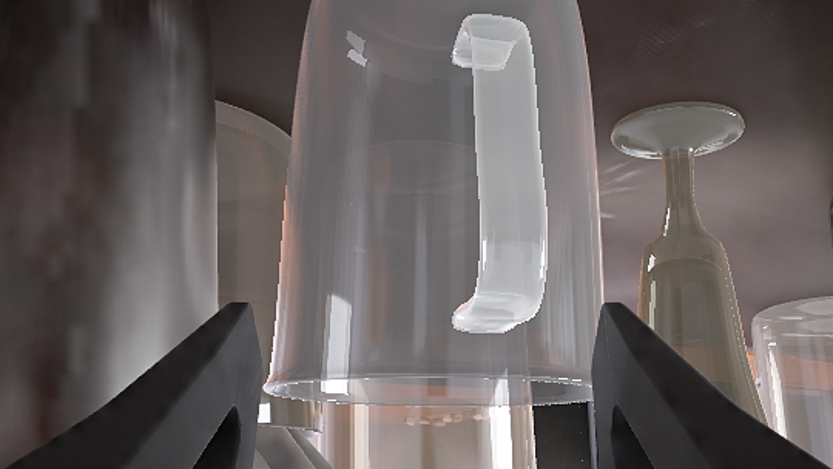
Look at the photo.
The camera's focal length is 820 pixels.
Prompt: Compared with the jaws, is the small clear footed glass seen at x=698, y=296 on the left or the right?
Response: Measured against the claw, the small clear footed glass seen at x=698, y=296 lies right.

Prompt: The small clear cup seen at x=445, y=20: nearer than 0.11m to the end effector's fingertips? Answer yes or no.
Response: yes

Prompt: In the approach direction, what's the distance between the fingertips and the small clear footed glass seen at x=698, y=296?
Response: In the pointing direction, the distance still to close between the jaws and the small clear footed glass seen at x=698, y=296 is 0.090m.

Prompt: how far left or right do the fingers have to go to be in line with the point at x=8, y=230
Response: To line the gripper up with the point at x=8, y=230, it needs to move 0.068m to the left.

